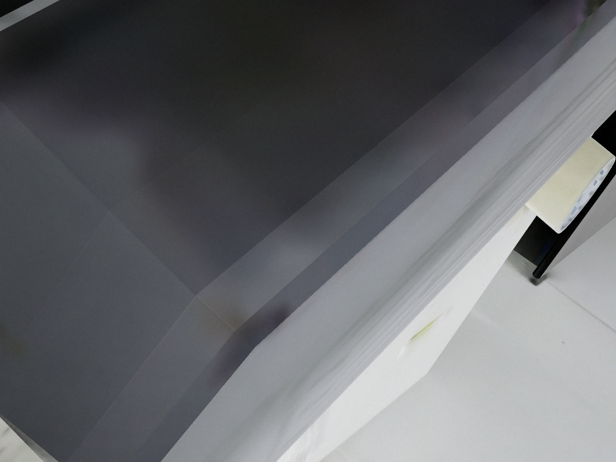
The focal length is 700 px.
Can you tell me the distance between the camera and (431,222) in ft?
0.28

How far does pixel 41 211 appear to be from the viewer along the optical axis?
0.06 m

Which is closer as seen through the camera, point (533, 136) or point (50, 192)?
point (50, 192)

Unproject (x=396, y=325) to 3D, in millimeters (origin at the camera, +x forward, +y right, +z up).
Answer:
(170, 22, -23)

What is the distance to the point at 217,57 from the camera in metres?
0.06

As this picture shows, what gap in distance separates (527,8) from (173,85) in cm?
3.8

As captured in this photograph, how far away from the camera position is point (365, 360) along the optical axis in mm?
175

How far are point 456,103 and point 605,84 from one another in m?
0.09

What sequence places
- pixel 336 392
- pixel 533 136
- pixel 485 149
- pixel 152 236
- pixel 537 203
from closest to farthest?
pixel 152 236 < pixel 485 149 < pixel 533 136 < pixel 336 392 < pixel 537 203

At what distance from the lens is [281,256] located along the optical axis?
56 millimetres

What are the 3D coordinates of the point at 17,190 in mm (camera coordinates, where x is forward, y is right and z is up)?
(55, -23, 3)

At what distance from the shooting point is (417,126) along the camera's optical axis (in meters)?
0.06

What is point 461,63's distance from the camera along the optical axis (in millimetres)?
67

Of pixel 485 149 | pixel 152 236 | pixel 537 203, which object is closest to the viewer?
pixel 152 236

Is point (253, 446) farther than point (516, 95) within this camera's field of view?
Yes

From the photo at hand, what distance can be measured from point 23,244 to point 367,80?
0.03 m

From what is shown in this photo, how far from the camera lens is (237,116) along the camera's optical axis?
0.192 feet

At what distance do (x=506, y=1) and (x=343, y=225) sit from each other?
0.03m

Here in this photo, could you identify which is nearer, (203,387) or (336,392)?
(203,387)

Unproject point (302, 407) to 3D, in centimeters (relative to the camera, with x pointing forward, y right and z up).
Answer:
(13.0, -0.1, -3.3)

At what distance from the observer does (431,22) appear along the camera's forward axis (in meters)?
0.07

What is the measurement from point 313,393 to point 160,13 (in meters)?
0.08

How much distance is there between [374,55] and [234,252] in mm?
24
